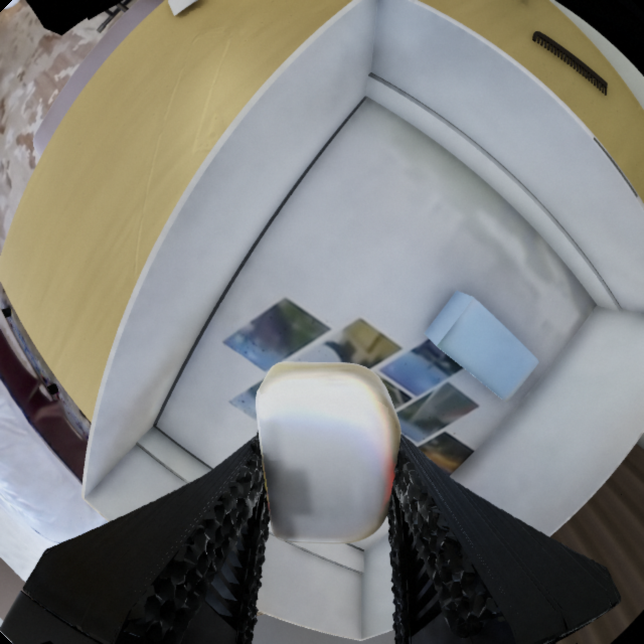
From where the picture was taken, the light blue small box at <470, 327> is about 6.0 inches away.
Between the surface at <44, 222> and the surface at <474, 62>, the one that comes first in depth is the surface at <474, 62>.
The distance from the camera to the surface at <271, 174> is 5.0 inches.
Given the surface at <215, 44> and the white rounded case at <329, 490>, the farther one from the lens is the surface at <215, 44>.
Of the surface at <232, 21> and the surface at <581, 215>, the camera is farther from the surface at <232, 21>.
The camera depth at the surface at <595, 533> is 23.3 inches.
The light blue small box at <470, 327> and the white rounded case at <329, 490> sit about 4.6 inches from each other.
